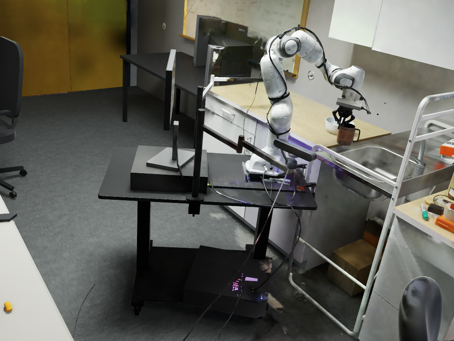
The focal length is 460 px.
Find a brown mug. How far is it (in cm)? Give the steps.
Position in the image: (349, 131)
Edges: (346, 146), (350, 123)
Span in the image = √((350 - 346)² + (146 - 123)²) = 23 px
Real span ≈ 13.5 cm
Depth = focal length · real span / span in the image = 460 · 13.5 / 23 = 270.0 cm
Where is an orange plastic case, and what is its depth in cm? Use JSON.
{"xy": [445, 222], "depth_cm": 191.5}
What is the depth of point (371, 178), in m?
2.311
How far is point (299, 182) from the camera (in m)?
2.522
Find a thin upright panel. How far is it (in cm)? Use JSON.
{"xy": [170, 75], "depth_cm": 214.4}
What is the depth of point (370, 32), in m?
3.032
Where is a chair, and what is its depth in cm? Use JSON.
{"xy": [416, 312], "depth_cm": 133.9}
